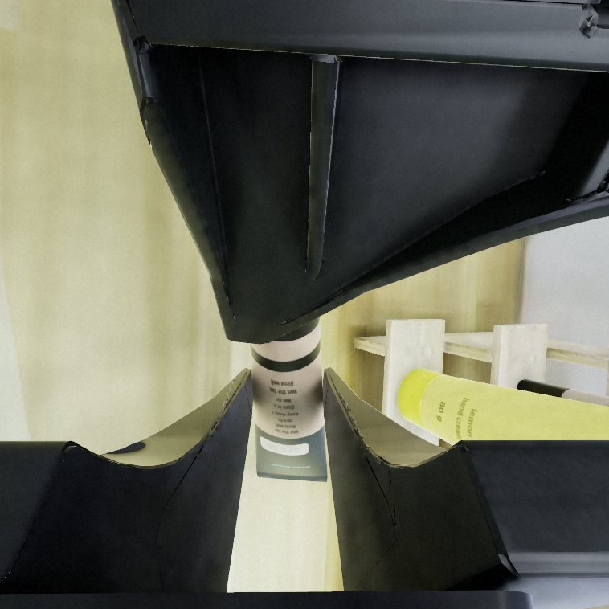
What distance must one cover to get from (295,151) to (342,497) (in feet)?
0.293

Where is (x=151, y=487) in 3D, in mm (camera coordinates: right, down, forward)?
(-22, 26, 53)

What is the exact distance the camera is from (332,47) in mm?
39

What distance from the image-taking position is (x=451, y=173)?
0.065 metres

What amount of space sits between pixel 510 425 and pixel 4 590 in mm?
205

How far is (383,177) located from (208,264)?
0.040 meters

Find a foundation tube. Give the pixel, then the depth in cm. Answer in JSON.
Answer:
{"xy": [288, 436], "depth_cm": 15.3}

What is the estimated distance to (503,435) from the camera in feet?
0.617

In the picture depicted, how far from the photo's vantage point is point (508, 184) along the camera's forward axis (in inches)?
2.56

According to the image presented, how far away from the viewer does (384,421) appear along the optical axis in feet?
0.298

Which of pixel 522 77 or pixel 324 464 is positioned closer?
pixel 522 77

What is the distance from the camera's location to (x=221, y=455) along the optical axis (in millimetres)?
95

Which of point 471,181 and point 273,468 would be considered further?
point 273,468

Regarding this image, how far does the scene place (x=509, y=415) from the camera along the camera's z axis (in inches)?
7.43

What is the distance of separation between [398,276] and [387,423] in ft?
0.119

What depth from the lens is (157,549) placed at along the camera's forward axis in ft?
0.184

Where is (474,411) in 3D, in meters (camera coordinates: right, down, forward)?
(0.091, 0.058, 0.203)

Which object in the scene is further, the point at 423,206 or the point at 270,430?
the point at 270,430
